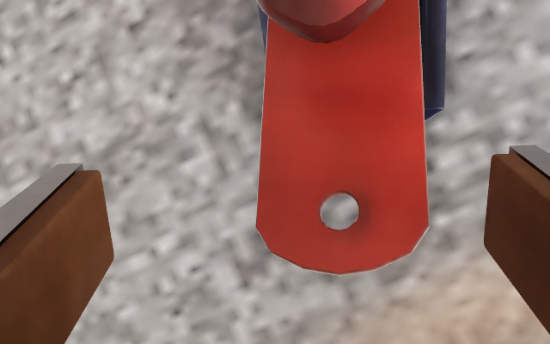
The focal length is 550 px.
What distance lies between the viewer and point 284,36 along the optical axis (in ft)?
0.37

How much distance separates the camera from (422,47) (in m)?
0.13

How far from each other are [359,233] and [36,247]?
0.05 metres

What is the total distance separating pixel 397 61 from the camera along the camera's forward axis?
0.343 ft

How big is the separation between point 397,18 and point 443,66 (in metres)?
0.02

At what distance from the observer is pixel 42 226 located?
0.06 m

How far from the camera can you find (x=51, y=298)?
0.06 metres

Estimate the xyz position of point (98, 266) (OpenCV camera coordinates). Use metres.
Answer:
(-0.025, 0.013, 0.078)

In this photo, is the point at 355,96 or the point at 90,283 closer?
the point at 90,283

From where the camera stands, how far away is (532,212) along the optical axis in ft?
0.22

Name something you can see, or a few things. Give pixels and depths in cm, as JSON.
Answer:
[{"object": "red plane iron", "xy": [371, 119], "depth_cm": 10.2}]

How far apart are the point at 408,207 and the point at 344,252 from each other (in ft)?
0.04

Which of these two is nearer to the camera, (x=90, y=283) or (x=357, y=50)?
(x=90, y=283)

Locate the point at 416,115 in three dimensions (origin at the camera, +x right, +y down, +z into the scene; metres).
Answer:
(0.026, -0.010, 0.100)

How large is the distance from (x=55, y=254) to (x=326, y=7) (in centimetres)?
5.5

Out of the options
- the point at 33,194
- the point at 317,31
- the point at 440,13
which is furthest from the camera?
the point at 440,13

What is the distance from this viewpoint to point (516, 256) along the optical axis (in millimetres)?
72

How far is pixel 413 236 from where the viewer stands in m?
0.09
